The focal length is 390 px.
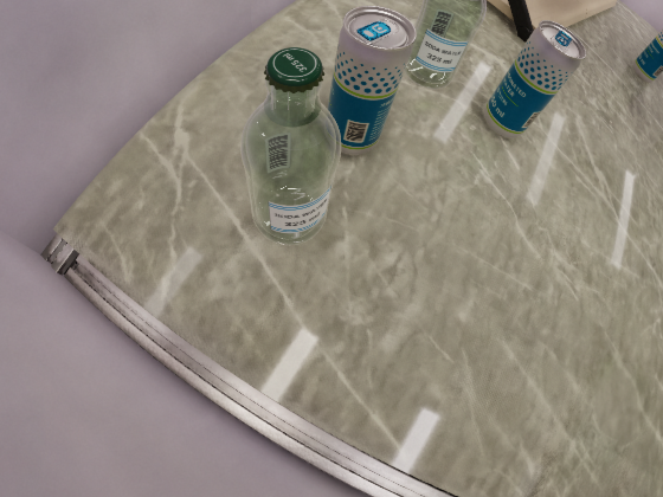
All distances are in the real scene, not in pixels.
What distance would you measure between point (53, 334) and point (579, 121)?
577 millimetres

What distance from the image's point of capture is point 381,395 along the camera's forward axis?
0.916ft

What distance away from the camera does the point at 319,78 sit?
0.552 feet

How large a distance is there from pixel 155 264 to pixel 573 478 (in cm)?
42.1

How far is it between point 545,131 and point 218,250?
38.7cm

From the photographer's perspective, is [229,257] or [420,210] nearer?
[229,257]

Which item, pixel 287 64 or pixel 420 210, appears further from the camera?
pixel 420 210

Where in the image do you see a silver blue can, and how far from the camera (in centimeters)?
[362, 110], 28.5 centimeters

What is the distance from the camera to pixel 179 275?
0.966 feet

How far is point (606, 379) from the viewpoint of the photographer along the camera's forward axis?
0.983 ft

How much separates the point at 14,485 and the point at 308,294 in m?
0.255

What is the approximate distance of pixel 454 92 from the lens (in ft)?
1.306

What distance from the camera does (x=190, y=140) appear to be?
0.339 meters

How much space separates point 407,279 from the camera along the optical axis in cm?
31.4

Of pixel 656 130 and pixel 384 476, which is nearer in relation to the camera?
pixel 384 476

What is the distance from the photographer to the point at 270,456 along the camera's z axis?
0.808 feet

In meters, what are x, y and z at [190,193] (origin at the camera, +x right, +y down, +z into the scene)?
(-0.124, -0.048, 0.320)

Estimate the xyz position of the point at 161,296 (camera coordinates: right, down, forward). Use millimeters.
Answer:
(-136, 38, 287)
